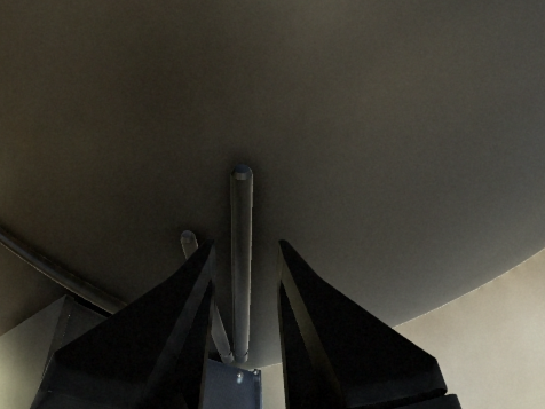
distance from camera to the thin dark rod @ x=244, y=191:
11.4 cm.
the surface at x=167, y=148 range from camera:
10.8 cm.
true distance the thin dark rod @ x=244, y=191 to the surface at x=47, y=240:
12.3 cm.
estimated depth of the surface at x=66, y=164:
10.9 cm.
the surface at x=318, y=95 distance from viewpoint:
9.7 cm.
